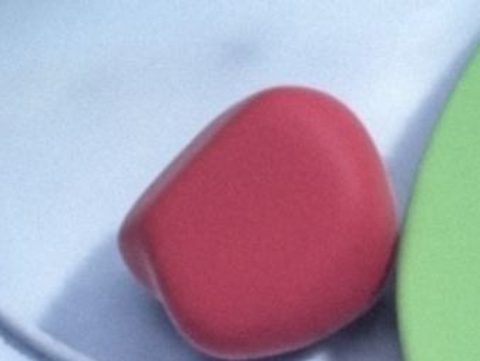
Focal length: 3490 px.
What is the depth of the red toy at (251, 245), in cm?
68.8
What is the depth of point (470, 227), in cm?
68.5
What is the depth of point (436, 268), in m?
0.678
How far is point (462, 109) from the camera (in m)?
0.707
